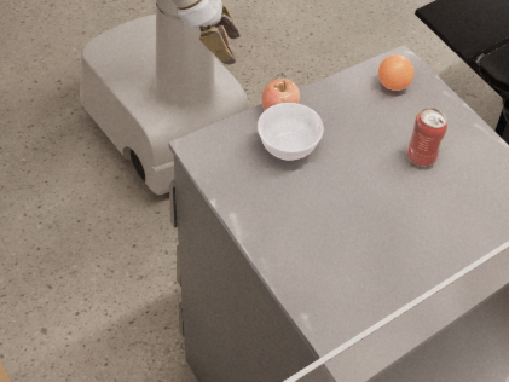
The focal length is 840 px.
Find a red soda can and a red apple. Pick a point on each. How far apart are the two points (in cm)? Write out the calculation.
Red soda can: pixel (427, 122), depth ~ 161.8 cm
Red apple: pixel (290, 90), depth ~ 170.6 cm
Offset across the image ~ 27.7 cm
Depth offset = 170.6 - 161.8 = 8.8 cm
Total distance = sqrt(offset across the image**2 + depth offset**2) = sqrt(27.7**2 + 8.8**2) = 29.1 cm
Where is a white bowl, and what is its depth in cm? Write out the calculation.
Pixel: (279, 122)
Opposite edges: (262, 140), (321, 120)
Span in the image = sqrt((321 - 262)**2 + (140 - 120)**2) = 62 px
Real span ~ 12.9 cm
Depth = focal length * real span / span in the image = 840 * 12.9 / 62 = 174.8 cm
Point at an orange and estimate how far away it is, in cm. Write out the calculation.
Pixel: (400, 74)
Opposite edges: (383, 59), (408, 85)
Span in the image = sqrt((408 - 383)**2 + (85 - 59)**2) = 36 px
Real span ~ 7.7 cm
Depth = focal length * real span / span in the image = 840 * 7.7 / 36 = 179.7 cm
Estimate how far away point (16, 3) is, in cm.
321.9
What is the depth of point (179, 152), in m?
1.652
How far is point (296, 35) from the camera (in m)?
3.263
